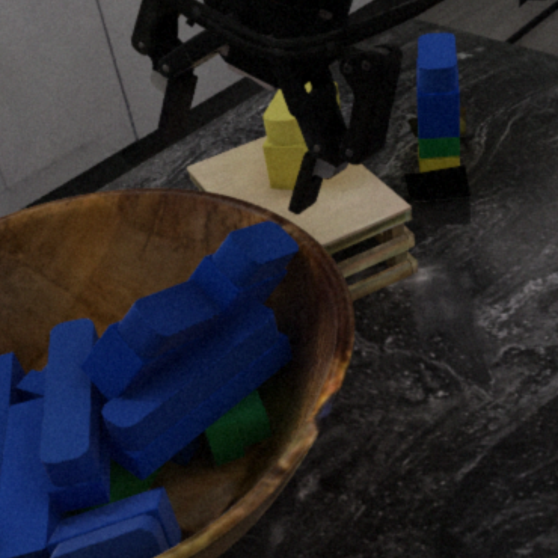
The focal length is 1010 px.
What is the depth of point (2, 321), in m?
0.723
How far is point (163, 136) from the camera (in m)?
0.583
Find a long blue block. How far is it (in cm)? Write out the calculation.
Location: (190, 374)
Endpoints: (110, 453), (275, 321)
Span in pixels = sqrt((275 - 110)**2 + (453 - 321)**2) = 211 px
Real span ~ 12.7 cm
Depth = focal length * real span / span in pixels = 1010 * 12.7 / 211 = 60.8 cm
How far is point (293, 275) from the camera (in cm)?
65.9
